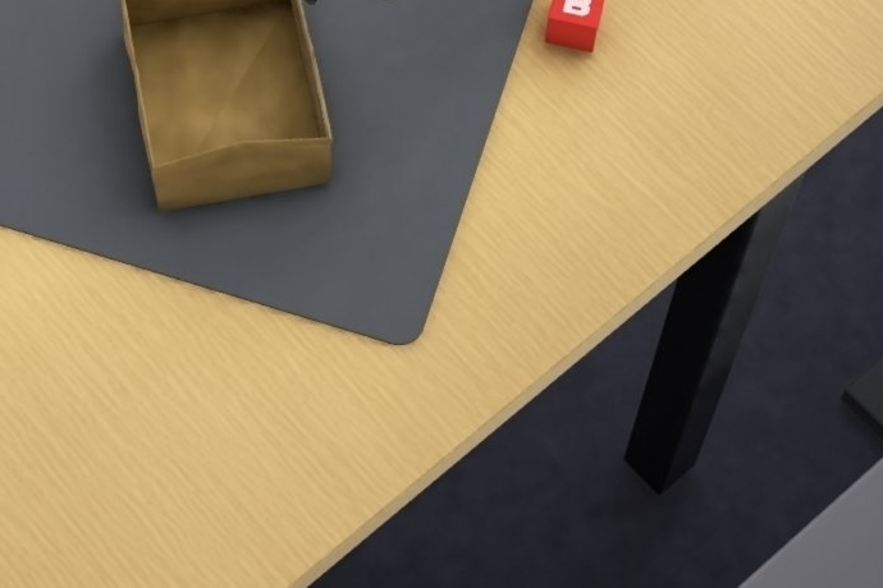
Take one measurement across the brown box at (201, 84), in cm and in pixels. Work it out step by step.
True size ≈ 11.1 cm
Edges: (137, 96), (317, 64)
Size in pixels = √((317 − 137)² + (96 − 64)²) = 183 px
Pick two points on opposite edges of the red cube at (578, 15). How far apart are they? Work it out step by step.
True size ≈ 3.0 cm
Edges: (550, 9), (600, 20)
Size in pixels = √((600 − 550)² + (20 − 9)²) = 51 px
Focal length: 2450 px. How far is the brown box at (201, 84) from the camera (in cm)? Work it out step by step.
Distance = focal length × true size ÷ size in pixels = 2450 × 11.1 ÷ 183 = 148.6 cm
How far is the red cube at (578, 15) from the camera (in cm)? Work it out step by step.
Distance = focal length × true size ÷ size in pixels = 2450 × 3.0 ÷ 51 = 144.1 cm
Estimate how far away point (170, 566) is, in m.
1.308
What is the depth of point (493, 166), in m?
1.417
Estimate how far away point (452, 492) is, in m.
2.100
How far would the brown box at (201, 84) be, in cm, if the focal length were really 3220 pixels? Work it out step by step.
Distance = focal length × true size ÷ size in pixels = 3220 × 11.1 ÷ 183 = 195.3 cm
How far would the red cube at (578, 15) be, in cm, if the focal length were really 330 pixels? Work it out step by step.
Distance = focal length × true size ÷ size in pixels = 330 × 3.0 ÷ 51 = 19.4 cm
